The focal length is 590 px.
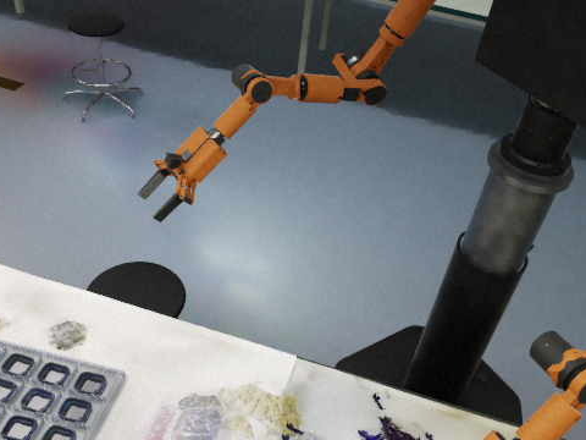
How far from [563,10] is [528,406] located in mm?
1666

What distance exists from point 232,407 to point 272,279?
1.365 metres

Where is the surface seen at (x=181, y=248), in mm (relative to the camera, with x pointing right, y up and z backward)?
(-484, -125, -2598)

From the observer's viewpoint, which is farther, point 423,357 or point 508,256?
point 423,357

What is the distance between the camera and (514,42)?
3.244ft

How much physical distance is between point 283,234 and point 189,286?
52.4 cm

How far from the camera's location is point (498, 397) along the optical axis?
1.692m

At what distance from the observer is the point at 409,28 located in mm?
1286

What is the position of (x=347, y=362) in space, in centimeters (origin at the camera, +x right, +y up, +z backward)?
(15.9, -41.7, -173.7)

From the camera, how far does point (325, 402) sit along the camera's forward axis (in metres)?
1.184

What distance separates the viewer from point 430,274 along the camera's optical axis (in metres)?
2.628

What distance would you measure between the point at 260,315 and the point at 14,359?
4.131ft

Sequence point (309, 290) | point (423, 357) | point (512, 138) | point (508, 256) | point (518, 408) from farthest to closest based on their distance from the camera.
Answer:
1. point (309, 290)
2. point (518, 408)
3. point (423, 357)
4. point (508, 256)
5. point (512, 138)

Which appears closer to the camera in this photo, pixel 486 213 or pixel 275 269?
pixel 486 213

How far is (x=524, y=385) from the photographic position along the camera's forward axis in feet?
7.275

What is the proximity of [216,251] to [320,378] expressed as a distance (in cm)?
144.7

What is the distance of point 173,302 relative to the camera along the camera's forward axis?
174.0cm

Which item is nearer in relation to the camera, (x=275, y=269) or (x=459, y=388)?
(x=459, y=388)

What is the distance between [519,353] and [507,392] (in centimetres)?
68.4

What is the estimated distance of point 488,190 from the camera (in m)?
1.162

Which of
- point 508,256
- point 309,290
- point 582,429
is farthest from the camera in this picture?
point 309,290

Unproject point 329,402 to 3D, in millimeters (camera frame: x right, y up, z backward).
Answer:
(72, -365, -1185)

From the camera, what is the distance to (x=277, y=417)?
3.739 ft
